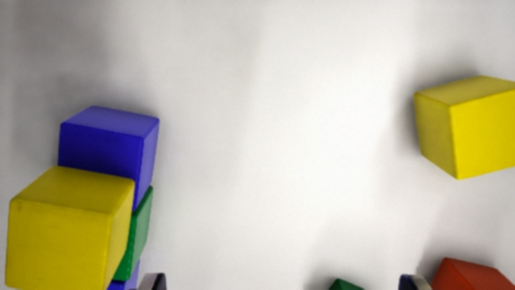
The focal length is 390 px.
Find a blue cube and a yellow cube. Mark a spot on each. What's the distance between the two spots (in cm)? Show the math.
Blue cube: at (95, 135), depth ≈ 22.8 cm
Yellow cube: at (454, 126), depth ≈ 23.3 cm
Difference across the image ≈ 21.1 cm
Depth difference = 23.3 - 22.8 = 0.5 cm
Total distance = √(difference across the image² + depth difference²) = √(21.1² + 0.5²) = 21.1 cm
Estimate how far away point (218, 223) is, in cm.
30.4
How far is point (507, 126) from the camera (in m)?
0.235
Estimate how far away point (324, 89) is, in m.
0.275
